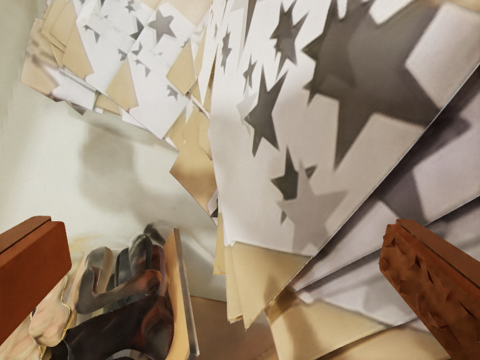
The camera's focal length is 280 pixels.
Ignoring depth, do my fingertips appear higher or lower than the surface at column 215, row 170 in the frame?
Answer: In the frame, the fingertips appear lower than the surface at column 215, row 170.
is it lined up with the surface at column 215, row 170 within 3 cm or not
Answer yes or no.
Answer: No
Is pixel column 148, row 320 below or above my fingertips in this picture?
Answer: In the picture, pixel column 148, row 320 is below the fingertips.
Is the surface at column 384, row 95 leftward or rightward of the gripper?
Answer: Should be right.
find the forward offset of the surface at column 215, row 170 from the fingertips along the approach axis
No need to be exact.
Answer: Close to 9 in.
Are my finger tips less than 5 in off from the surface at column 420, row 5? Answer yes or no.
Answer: Yes
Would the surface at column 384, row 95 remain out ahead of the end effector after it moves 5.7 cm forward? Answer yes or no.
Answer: No
